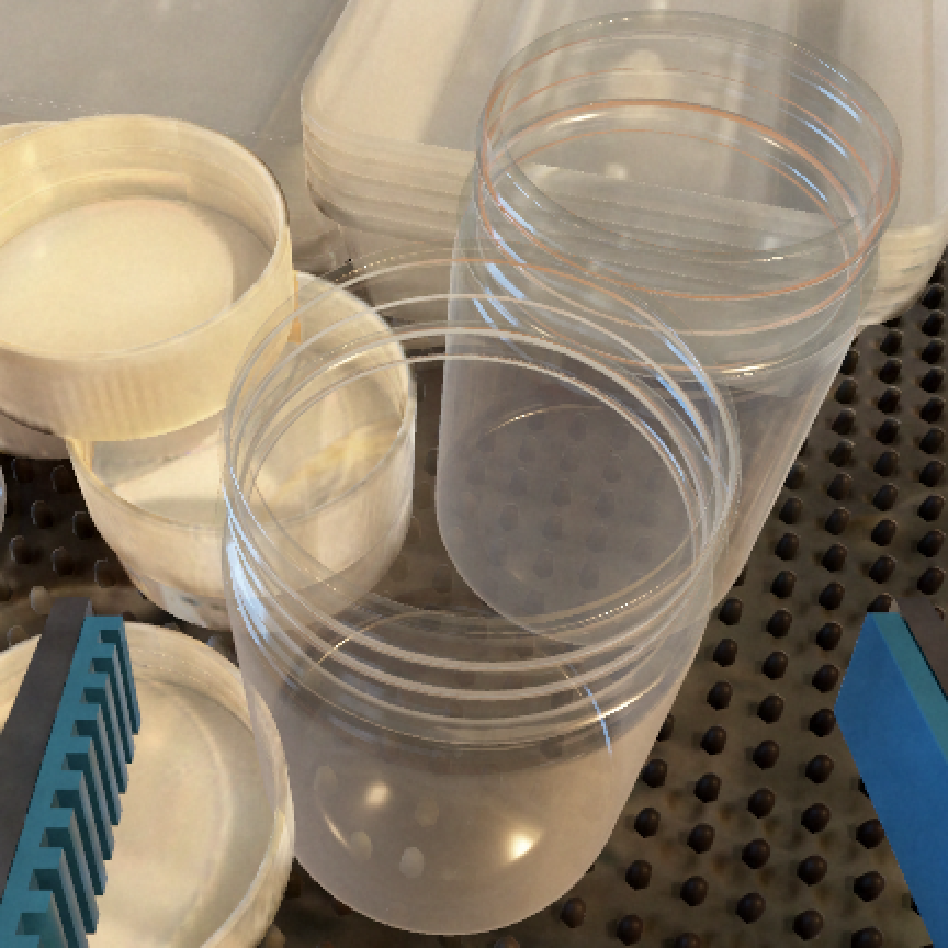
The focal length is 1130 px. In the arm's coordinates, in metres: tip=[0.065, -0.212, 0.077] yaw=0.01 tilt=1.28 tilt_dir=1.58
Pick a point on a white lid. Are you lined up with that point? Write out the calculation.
White lid: at (108, 281)
Going straight down, the gripper lands at: (450, 882)
Offset right in the picture ~ -0.061 m
Offset up in the picture ~ 0.095 m
Picture right, in the arm's axes = (cos(yaw), sin(yaw)) = (cos(0.01), sin(0.01)) = (1.000, 0.010)
Picture up, in the arm's axes = (-sin(yaw), cos(yaw)) = (-0.010, 1.000)
Move = offset right * picture right + offset up * picture up = -0.061 * (1.000, 0.010) + 0.095 * (-0.010, 1.000) = (-0.062, 0.094) m
Target = tip + move = (0.065, -0.212) + (-0.062, 0.094) = (0.003, -0.118) m
Length of the move = sqrt((-0.062)**2 + 0.094**2) = 0.113 m
Lined up (within 0.02 m)? 0.113 >= 0.02, so no
